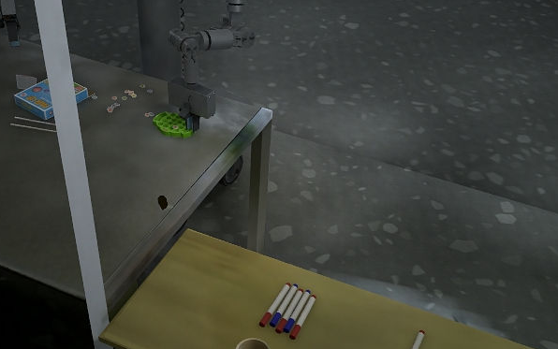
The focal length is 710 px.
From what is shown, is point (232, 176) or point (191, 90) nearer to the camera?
point (191, 90)

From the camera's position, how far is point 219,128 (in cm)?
232.4

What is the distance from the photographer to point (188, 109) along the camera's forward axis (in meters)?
2.202

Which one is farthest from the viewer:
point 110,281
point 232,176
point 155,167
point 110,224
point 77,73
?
point 232,176

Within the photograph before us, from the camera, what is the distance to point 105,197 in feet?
6.634

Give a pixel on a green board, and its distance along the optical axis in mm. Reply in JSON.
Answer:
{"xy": [164, 119], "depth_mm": 2321}

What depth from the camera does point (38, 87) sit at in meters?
2.398

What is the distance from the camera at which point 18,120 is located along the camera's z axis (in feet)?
7.555

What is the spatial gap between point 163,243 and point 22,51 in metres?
1.179

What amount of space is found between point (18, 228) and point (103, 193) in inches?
10.04

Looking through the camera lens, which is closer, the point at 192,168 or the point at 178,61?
the point at 192,168

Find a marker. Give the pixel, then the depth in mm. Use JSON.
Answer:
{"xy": [294, 315], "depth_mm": 1722}

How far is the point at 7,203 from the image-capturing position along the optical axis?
1982mm

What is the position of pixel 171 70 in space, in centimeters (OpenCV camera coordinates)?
(-40.9, -39.7, 270.3)

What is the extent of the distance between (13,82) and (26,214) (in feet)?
2.373

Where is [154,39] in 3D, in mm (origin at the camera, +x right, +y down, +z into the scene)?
(-460, -496, 2607)

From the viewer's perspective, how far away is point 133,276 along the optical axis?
1.800 meters

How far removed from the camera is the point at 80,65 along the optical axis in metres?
2.594

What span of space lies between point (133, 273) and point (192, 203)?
307mm
